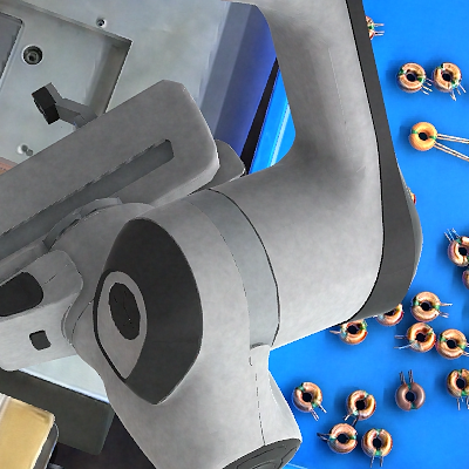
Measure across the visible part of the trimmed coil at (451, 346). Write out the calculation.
Actual size ≈ 2.2 cm
Edges: (448, 329), (454, 358)
Apparent size = √((454 − 448)² + (358 − 329)²) = 30 px
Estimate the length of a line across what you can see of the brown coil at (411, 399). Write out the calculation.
Actual size ≈ 2.3 cm
Edges: (401, 382), (417, 409)
Apparent size = √((417 − 401)² + (409 − 382)²) = 31 px
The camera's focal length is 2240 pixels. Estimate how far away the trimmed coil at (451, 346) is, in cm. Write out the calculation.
Depth = focal length × actual size ÷ apparent size = 2240 × 2.2 ÷ 30 = 164.3 cm
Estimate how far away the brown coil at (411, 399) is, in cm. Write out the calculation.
Depth = focal length × actual size ÷ apparent size = 2240 × 2.3 ÷ 31 = 166.2 cm
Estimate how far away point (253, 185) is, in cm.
122.2
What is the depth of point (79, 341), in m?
1.304
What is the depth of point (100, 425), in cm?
202.8
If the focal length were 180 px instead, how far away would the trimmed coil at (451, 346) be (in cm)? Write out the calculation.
Depth = focal length × actual size ÷ apparent size = 180 × 2.2 ÷ 30 = 13.2 cm
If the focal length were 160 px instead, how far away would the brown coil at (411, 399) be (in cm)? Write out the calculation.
Depth = focal length × actual size ÷ apparent size = 160 × 2.3 ÷ 31 = 11.9 cm
